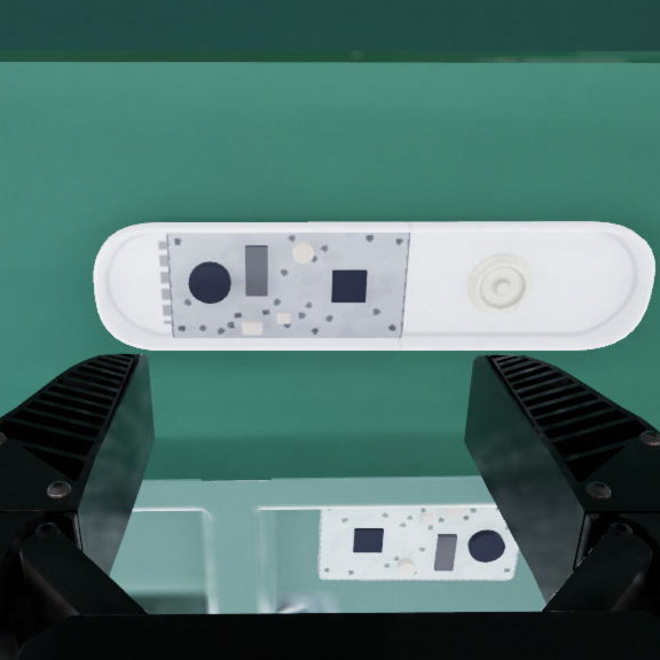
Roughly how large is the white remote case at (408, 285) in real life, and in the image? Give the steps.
Physical size ≈ 15.6 cm
Edge pixels: (94, 285), (653, 285)
Size in the image = 653 − 94 = 559 px
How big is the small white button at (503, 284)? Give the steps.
Physical size ≈ 1.9 cm
Edge pixels: (466, 284), (533, 284)
Size in the image = 533 − 466 = 67 px
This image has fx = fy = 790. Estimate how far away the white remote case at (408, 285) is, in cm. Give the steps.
Distance = focal length × physical size ÷ size in the image = 790 × 15.6 ÷ 559 = 22.0 cm
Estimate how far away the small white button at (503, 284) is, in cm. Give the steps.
Distance = focal length × physical size ÷ size in the image = 790 × 1.9 ÷ 67 = 22.4 cm
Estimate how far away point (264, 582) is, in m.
0.247
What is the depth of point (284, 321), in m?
0.222
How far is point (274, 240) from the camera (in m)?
0.214
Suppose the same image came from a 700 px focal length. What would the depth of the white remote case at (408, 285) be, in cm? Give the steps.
Distance = focal length × physical size ÷ size in the image = 700 × 15.6 ÷ 559 = 19.5 cm
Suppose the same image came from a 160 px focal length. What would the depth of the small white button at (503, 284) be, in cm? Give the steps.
Distance = focal length × physical size ÷ size in the image = 160 × 1.9 ÷ 67 = 4.5 cm
